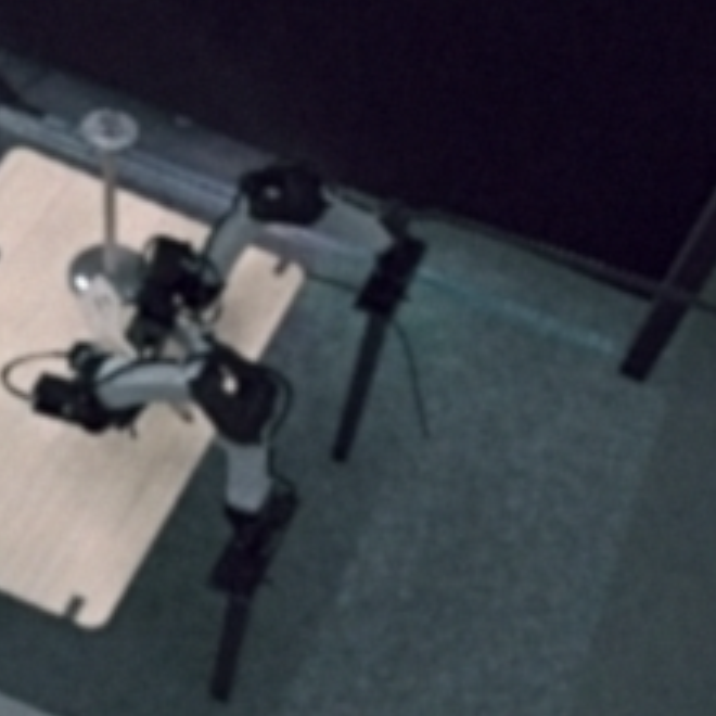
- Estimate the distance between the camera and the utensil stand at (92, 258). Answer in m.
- 2.52 m
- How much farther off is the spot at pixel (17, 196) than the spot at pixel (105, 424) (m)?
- 0.51 m
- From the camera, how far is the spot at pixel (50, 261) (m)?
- 2.51 m
